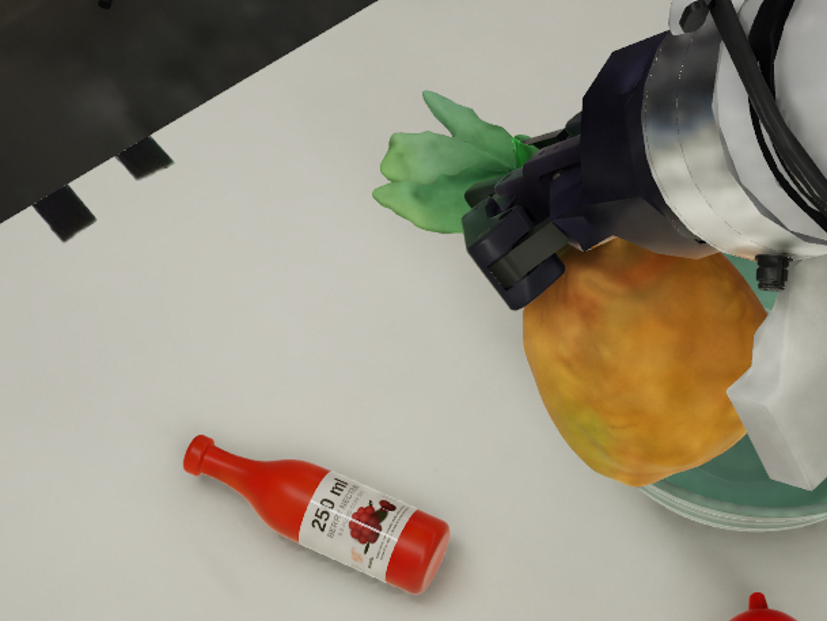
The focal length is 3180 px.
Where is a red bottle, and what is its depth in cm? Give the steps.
Position in the image: (295, 502)
Edges: (186, 449), (441, 563)
Apparent span = √((441 − 186)² + (563 − 449)²) = 279 px
Actual span ≈ 11.2 cm
Depth = focal length × actual span / apparent span = 3180 × 11.2 / 279 = 127.7 cm
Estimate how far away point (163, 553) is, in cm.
127.2
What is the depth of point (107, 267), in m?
1.336
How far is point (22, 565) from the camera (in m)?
1.268
